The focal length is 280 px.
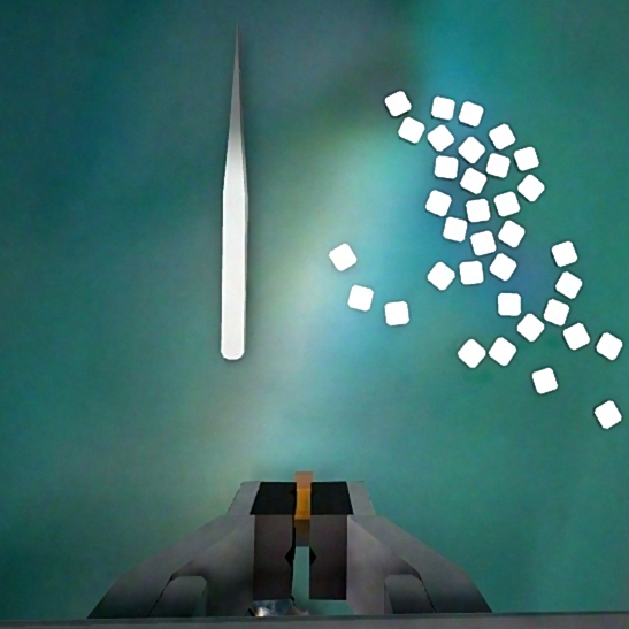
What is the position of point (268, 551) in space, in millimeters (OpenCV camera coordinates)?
(-10, 51, 60)

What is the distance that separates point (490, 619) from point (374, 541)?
0.026 meters

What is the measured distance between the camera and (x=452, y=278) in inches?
4.81

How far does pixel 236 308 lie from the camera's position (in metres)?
0.119

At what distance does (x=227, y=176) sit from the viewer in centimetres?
11.9

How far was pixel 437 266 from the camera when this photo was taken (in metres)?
0.122

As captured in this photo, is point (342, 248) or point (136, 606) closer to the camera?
point (136, 606)

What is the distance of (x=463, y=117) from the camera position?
5.00 inches

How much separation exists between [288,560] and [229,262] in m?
0.099

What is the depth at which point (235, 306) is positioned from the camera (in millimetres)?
119

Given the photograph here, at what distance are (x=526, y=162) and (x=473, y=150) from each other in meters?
0.025

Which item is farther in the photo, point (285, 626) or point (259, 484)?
point (259, 484)

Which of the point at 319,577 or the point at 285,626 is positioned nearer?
the point at 285,626

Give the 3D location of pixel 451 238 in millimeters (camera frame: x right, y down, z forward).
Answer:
(61, -34, 123)

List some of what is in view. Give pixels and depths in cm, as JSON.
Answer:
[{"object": "tweezers", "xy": [239, 220], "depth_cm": 11.8}]

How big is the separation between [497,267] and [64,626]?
15.1 cm

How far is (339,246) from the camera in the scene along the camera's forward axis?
0.405 feet

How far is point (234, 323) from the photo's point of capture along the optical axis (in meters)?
0.119
